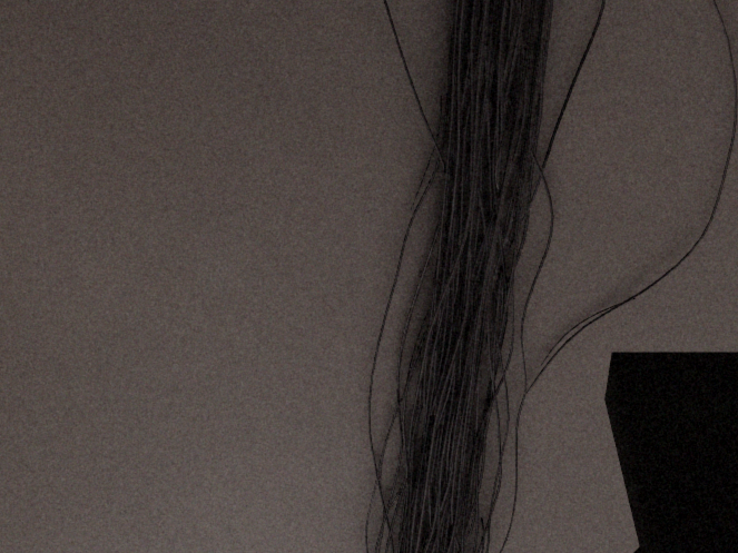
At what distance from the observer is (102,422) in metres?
0.304

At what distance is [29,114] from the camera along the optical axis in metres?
0.248

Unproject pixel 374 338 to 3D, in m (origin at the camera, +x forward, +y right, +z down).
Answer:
(0.289, 0.001, 0.011)

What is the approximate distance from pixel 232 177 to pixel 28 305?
45mm

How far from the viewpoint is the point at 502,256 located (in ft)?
0.880

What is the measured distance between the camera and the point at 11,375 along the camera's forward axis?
293 millimetres

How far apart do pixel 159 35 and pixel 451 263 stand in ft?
0.201

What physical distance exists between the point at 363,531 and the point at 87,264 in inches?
3.58

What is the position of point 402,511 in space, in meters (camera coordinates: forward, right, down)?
(0.325, 0.006, 0.045)

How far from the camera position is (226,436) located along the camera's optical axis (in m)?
0.308

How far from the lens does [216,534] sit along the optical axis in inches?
13.07

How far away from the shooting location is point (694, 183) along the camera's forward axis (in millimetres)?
264

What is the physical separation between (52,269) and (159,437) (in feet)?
0.157

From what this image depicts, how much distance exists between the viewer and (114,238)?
26.8 cm

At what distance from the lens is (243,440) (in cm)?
30.9

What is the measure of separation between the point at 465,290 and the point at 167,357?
5.4 centimetres

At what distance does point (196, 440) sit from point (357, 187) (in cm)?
7.0

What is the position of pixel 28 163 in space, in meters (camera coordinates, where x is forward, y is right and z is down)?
(0.255, -0.051, -0.017)
